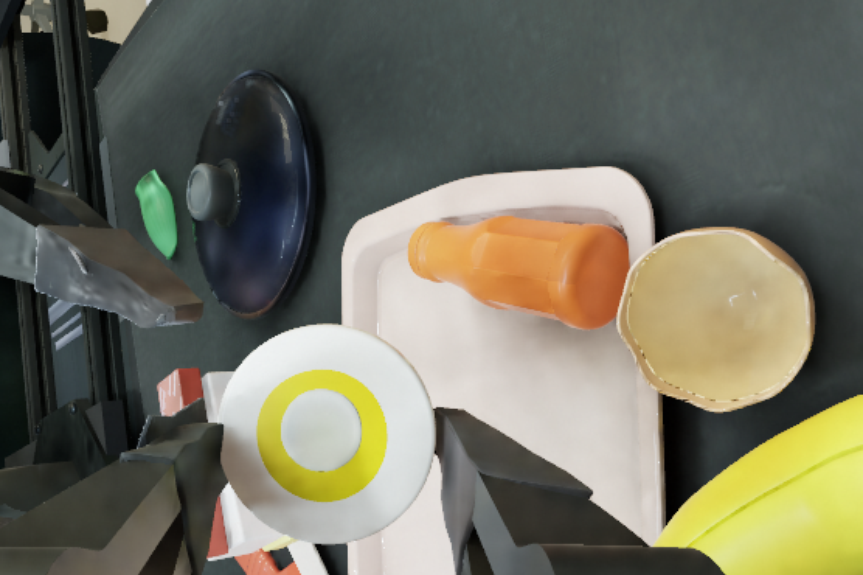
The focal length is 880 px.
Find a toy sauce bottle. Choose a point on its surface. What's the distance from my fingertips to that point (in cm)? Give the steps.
Where the fingertips would meet: pixel (331, 432), depth ~ 16.5 cm
Toy sauce bottle: pixel (558, 258), depth ~ 23.4 cm
Ahead = object depth - fingertip depth = 23.4 - 16.5 = 6.9 cm
Right of the fingertips ~ 5.8 cm
Down from the fingertips ~ -3.9 cm
Straight-line distance = sqrt(ahead**2 + right**2 + down**2) = sqrt(6.9**2 + 5.8**2 + (-3.9)**2) = 9.8 cm
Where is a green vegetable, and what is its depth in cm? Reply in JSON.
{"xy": [155, 202], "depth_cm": 52.1}
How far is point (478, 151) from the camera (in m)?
0.303
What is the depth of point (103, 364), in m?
0.593
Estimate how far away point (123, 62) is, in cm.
58.3
